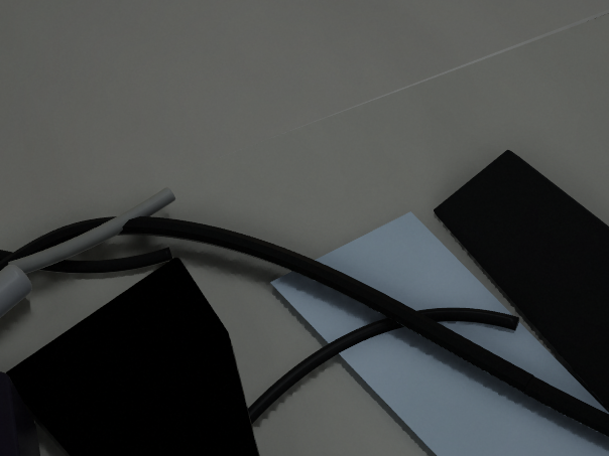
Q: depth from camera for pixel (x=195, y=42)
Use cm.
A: 59.8 cm.
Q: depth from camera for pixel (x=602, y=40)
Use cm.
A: 57.0 cm.
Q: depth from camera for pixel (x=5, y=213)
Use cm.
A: 55.4 cm.
